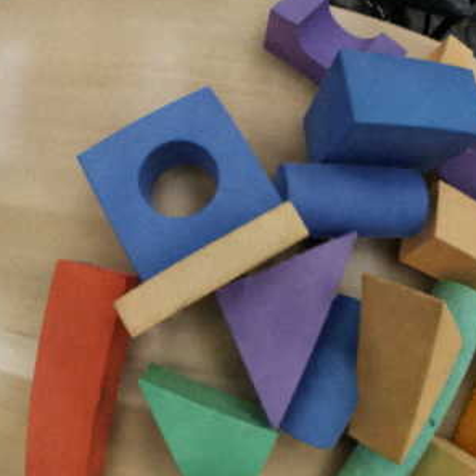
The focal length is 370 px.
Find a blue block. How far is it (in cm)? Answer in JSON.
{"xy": [198, 135], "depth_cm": 17.0}
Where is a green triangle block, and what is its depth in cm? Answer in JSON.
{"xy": [193, 425], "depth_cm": 16.6}
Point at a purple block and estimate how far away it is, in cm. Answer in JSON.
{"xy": [269, 299], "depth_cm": 16.8}
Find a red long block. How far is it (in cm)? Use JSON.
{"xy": [81, 314], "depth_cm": 16.7}
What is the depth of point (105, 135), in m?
0.208
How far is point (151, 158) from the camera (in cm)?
17.7
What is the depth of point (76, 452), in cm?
16.5
